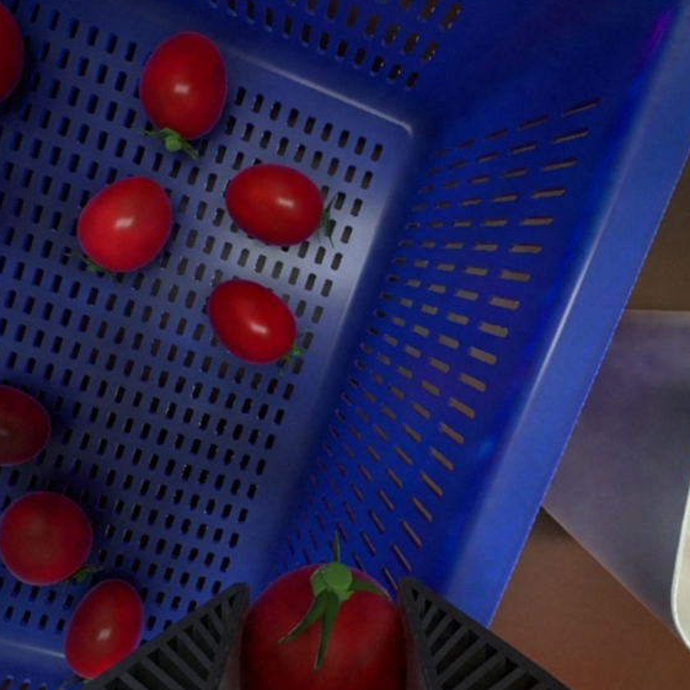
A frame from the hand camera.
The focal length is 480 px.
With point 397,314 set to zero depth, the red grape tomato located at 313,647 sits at -9.9cm.
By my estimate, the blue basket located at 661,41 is 10.2cm from the camera.
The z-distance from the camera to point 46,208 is 18.4cm.
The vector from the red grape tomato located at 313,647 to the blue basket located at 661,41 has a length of 13.5cm.
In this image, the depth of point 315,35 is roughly 16.9cm.
